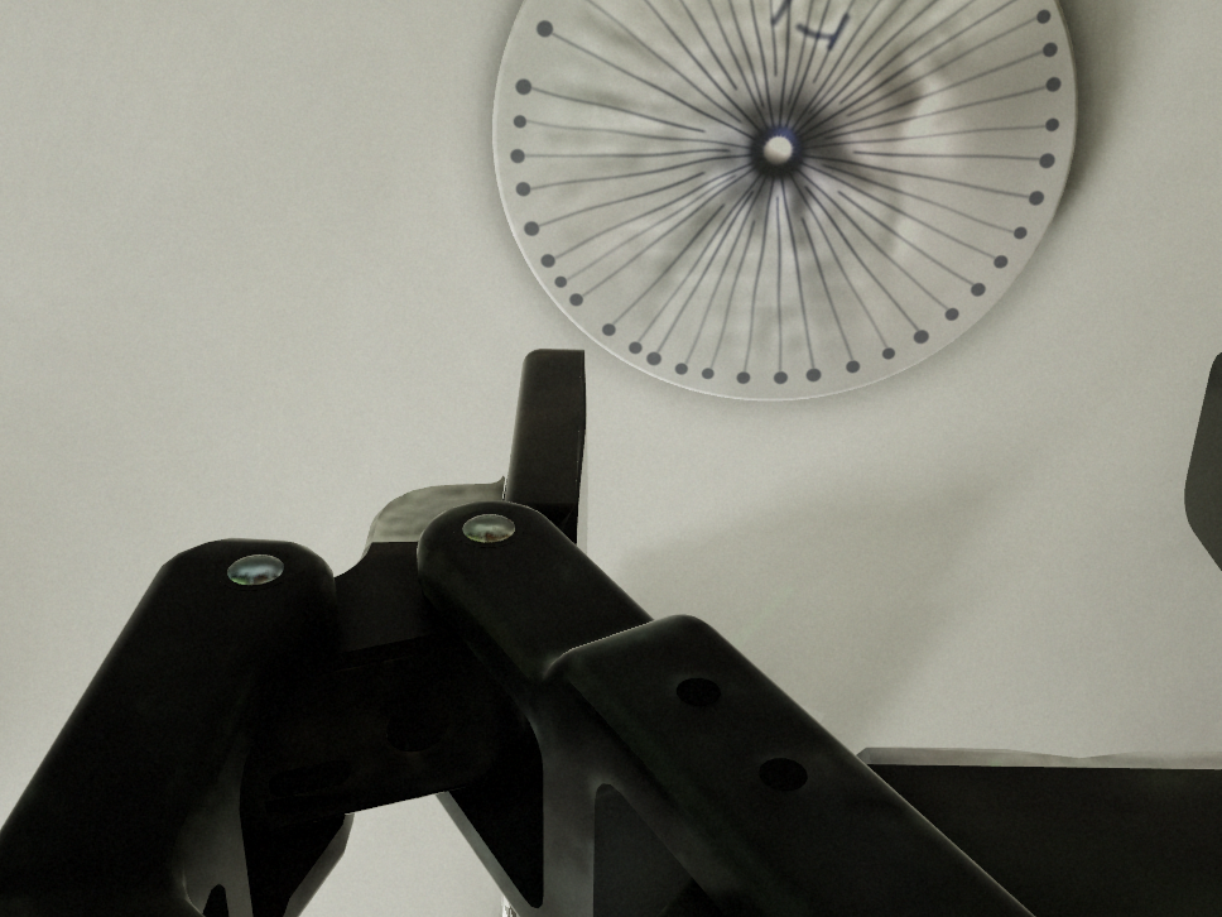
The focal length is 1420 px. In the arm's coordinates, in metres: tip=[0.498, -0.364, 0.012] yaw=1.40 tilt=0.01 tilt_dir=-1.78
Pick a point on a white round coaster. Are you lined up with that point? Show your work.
White round coaster: at (749, 142)
Where the gripper would land: (796, 160)
Error right in the picture ≈ -0.009 m
Error up in the picture ≈ 0.004 m
Picture right, in the arm's axes = (cos(yaw), sin(yaw)) = (cos(1.40), sin(1.40)) = (0.170, 0.985)
Picture up, in the arm's axes = (-sin(yaw), cos(yaw)) = (-0.985, 0.170)
Move = error right · picture right + error up · picture up = -0.009 · (0.170, 0.985) + 0.004 · (-0.985, 0.170) = (-0.005, -0.008) m
Target = tip + move = (0.498, -0.364) + (-0.005, -0.008) = (0.493, -0.372) m
Distance to move = √((-0.005)² + (-0.008)²) = 0.009 m
Lined up (within 0.02 m)? 0.009 < 0.02, so yes
